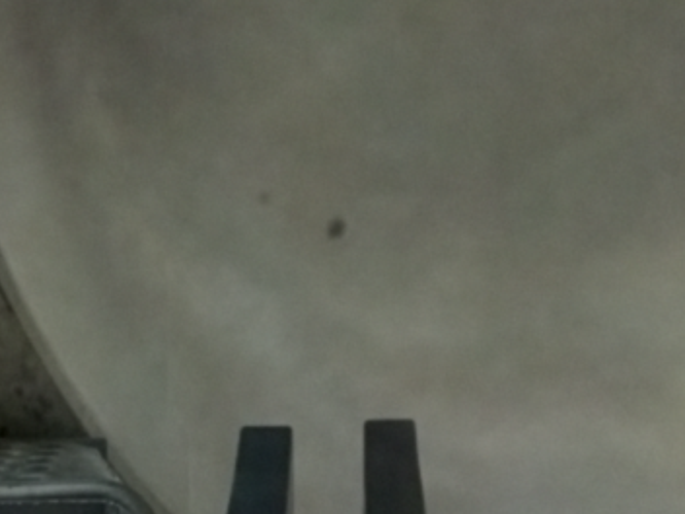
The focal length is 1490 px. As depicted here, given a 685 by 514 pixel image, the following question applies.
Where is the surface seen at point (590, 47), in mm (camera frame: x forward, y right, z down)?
(457, 76, -64)

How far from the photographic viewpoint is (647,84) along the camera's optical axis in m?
0.457

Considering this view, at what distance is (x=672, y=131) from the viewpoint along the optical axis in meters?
0.458

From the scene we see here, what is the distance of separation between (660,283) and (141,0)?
180 millimetres

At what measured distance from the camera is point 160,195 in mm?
451

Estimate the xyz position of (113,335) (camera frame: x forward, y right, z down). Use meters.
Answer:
(0.396, -0.061, 0.021)

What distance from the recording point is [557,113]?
460 mm

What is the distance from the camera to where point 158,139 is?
1.484 ft

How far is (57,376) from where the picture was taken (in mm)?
333

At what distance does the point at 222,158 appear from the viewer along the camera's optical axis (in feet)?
1.499

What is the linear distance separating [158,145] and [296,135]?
1.67 inches

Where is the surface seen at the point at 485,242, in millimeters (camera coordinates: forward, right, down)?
(462, 44, -5)

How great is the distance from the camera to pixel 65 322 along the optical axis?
36.5 centimetres

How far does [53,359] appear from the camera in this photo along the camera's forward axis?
1.108 ft
